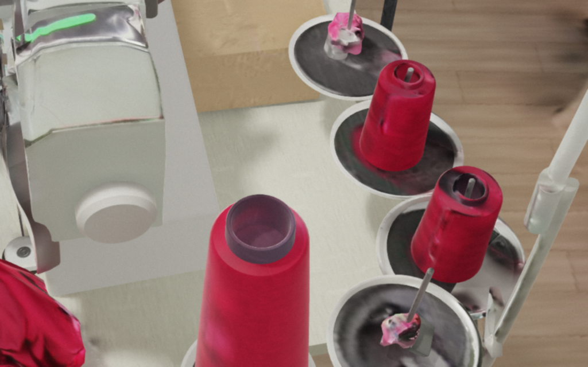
Operator: Which is closer: the white machine hand wheel located at (123, 206), the large red thread cone located at (244, 292)?
Robot: Going with the large red thread cone.
Operator: Compute the depth of point (414, 362) in camera coordinates.
Robot: That's 82.7 cm.
Operator: need distance the white machine hand wheel located at (123, 206) to the large red thread cone located at (244, 292)
Robot: They're about 20.4 cm apart.
